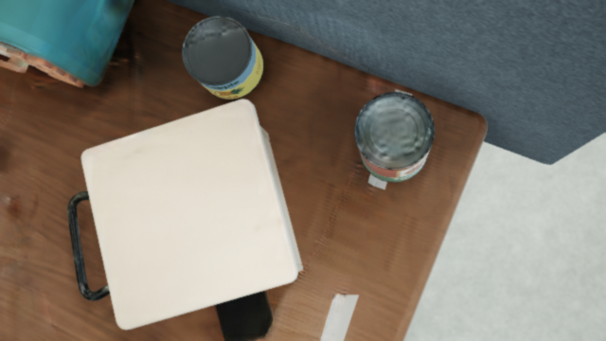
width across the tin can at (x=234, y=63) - 8 centimeters
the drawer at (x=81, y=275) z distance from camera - 56 centimeters
